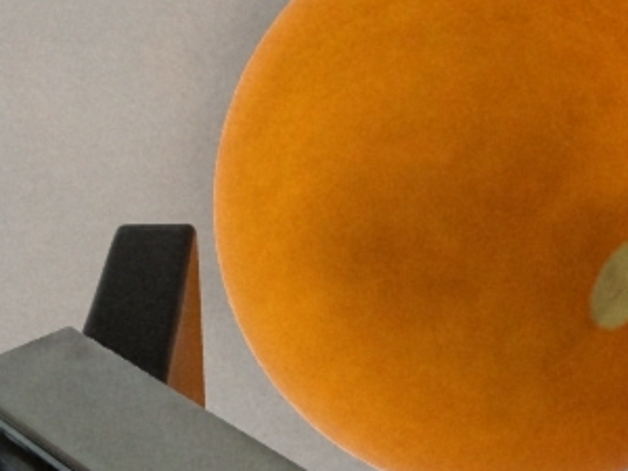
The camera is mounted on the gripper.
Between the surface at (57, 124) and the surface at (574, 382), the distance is three inches.
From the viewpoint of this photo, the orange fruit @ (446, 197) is seven inches away.
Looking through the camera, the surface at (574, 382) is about seven inches away.
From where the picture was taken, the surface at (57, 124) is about nine inches away.
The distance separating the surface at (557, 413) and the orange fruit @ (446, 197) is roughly one inch.
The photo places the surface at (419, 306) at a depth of seven inches.
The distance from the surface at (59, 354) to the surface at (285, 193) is three inches.
